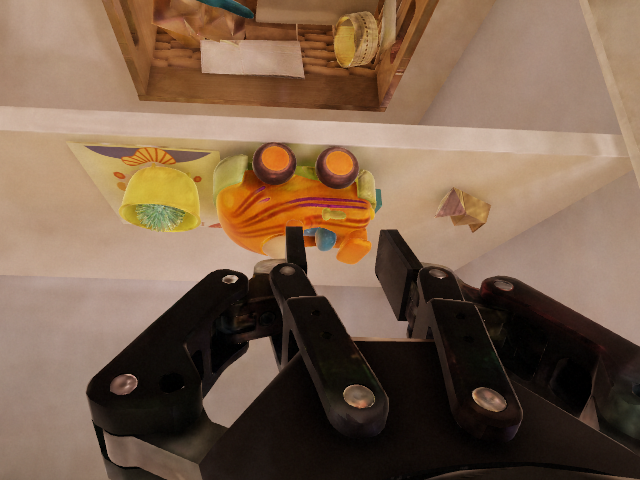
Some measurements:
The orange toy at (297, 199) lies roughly 9.7 centimeters from the fingertips.
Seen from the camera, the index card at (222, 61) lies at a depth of 47.3 centimeters.
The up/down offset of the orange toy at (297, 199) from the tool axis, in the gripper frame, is 1.1 centimeters down.
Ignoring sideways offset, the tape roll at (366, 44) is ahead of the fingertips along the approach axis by 32.1 centimeters.
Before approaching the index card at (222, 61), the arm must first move 9.2 centimeters to the left and 7.0 centimeters up.
